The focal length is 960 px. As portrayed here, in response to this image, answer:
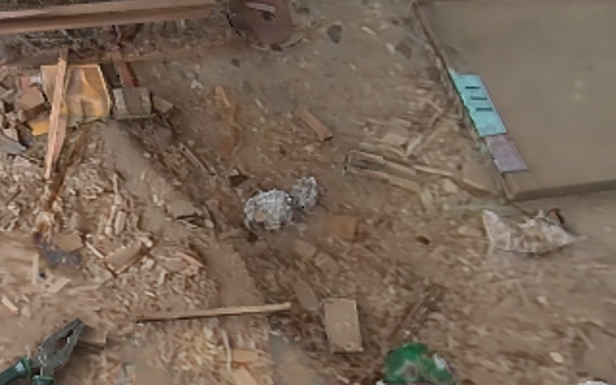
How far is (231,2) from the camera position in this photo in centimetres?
113.9

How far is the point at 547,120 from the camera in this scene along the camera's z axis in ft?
3.74

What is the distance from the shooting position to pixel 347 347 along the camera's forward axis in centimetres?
91.8

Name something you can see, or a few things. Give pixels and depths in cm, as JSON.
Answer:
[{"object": "green handled pliers", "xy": [20, 370], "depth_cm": 80.0}]

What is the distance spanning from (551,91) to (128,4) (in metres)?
0.52

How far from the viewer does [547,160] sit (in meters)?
1.10

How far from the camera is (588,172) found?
1.11m

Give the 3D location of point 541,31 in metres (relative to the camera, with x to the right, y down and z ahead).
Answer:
(0.292, -0.203, 1.229)

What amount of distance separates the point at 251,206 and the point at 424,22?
366 mm

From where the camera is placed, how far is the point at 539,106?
115.0cm

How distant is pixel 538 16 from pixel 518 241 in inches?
13.54

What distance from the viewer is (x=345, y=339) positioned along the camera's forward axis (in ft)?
3.03

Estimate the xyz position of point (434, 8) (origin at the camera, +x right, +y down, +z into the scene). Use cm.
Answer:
(15.5, -22.9, 119.9)

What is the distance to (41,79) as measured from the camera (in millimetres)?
992
